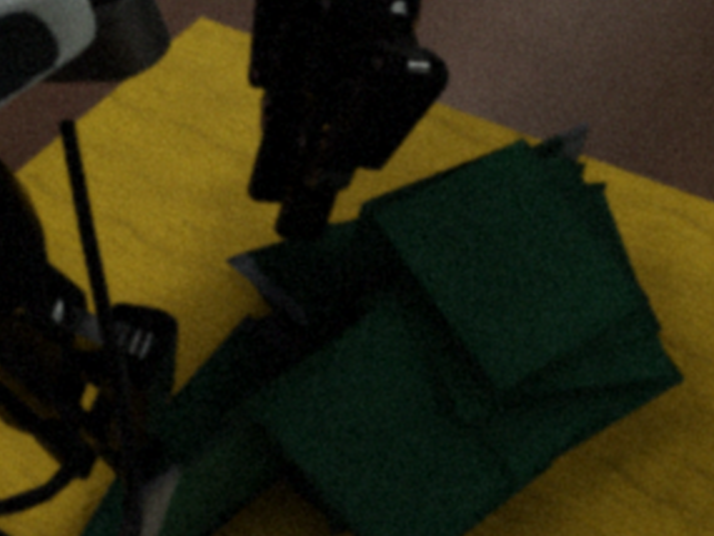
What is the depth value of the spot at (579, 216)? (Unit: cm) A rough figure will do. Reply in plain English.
50 centimetres or so.
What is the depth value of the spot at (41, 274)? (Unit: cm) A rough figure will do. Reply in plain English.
37 centimetres or so.
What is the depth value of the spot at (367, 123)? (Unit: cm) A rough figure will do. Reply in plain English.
47 centimetres or so.
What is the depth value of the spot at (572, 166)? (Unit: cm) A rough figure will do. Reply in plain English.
51 centimetres or so.
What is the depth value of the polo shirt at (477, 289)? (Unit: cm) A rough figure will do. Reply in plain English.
47 centimetres or so.
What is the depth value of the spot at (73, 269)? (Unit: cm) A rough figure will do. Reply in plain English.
58 centimetres or so.
